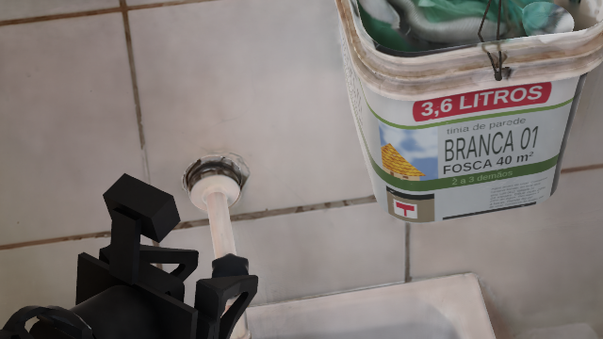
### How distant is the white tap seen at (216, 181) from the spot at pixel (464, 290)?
26.7 cm

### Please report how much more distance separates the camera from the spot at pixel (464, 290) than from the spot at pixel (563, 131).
30.3 cm

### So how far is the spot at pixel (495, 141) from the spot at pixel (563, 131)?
5.2 cm

